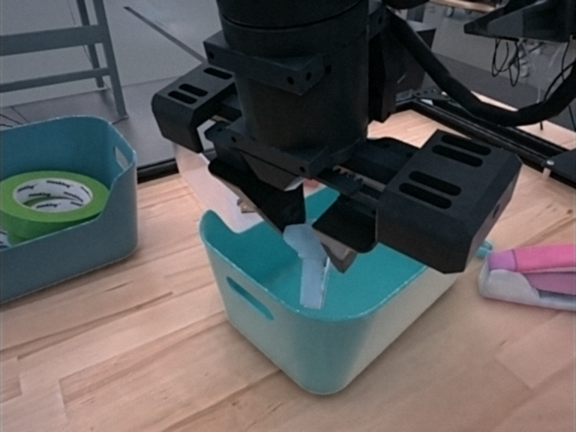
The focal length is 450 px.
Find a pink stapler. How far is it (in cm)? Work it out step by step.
Pixel: (532, 274)
Edges: (527, 246), (527, 305)
Span in the image = 305 - 246 = 59 px
True span: about 6.4 cm
Depth = focal length * true span / span in the image = 450 * 6.4 / 59 = 48.8 cm
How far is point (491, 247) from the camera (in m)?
0.553
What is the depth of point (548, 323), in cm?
47.0
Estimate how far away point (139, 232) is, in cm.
58.6
